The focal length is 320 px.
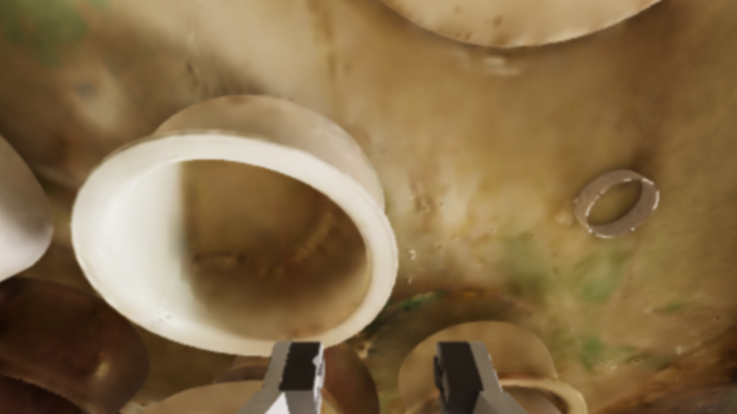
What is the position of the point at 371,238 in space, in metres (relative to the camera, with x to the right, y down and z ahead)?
(0.001, 0.014, 0.142)

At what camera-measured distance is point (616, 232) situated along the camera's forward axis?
22.7cm

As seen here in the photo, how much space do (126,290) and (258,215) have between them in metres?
0.078

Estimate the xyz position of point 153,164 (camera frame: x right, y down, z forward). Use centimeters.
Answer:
(-8.0, -1.6, 11.9)

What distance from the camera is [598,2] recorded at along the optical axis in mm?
147

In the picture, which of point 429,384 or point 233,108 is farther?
point 429,384

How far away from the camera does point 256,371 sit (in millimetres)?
221

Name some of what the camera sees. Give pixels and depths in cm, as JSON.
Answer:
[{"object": "small ring", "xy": [651, 193], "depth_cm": 21.3}]

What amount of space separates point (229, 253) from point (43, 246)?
0.100 m

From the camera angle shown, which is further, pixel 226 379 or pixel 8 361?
pixel 226 379

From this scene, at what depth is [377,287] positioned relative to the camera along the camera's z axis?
0.156 meters

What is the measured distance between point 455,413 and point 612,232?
0.202 m

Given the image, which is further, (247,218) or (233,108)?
(247,218)

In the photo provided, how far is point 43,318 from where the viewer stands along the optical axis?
0.186 meters

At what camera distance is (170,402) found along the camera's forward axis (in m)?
0.173

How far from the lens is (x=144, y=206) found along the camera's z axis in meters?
0.165

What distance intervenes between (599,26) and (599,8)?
0.41 inches

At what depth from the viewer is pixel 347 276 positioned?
19.6 centimetres
